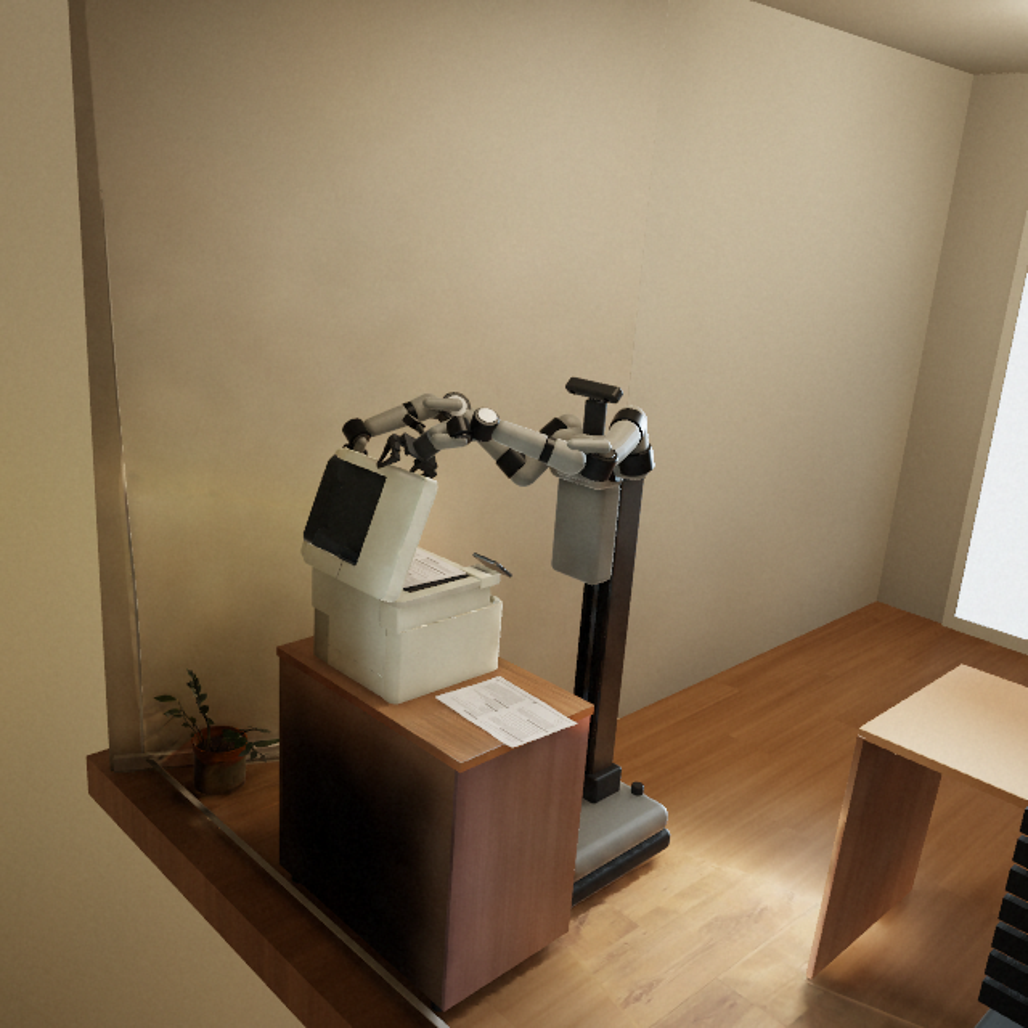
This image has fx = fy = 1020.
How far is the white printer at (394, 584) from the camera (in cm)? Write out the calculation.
Physical size ≈ 54.2 cm
Edges: (300, 553), (501, 620)
Apparent size = √((501 - 300)² + (620 - 553)²) = 212 px
Distance from the camera = focal length · physical size / apparent size = 1020 · 54.2 / 212 = 260.8 cm
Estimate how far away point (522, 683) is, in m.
2.650
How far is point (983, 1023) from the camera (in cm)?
198.4
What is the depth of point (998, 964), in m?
1.833
